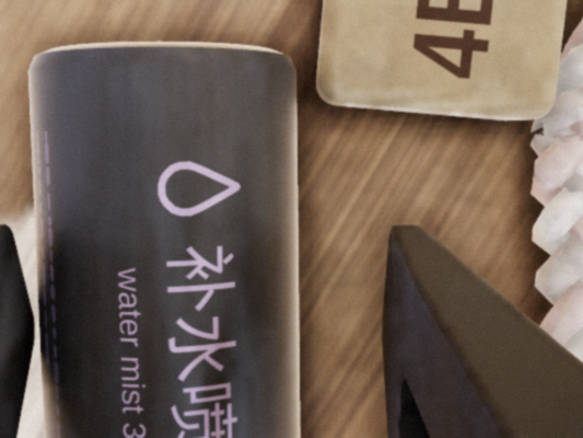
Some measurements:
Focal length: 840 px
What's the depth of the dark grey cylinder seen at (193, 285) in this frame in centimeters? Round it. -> approx. 8 cm
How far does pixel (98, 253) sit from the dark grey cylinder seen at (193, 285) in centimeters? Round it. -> approx. 1 cm
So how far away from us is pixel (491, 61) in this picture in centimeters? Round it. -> approx. 8 cm
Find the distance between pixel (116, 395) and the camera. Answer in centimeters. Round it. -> approx. 8 cm
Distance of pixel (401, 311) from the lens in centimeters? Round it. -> approx. 7 cm
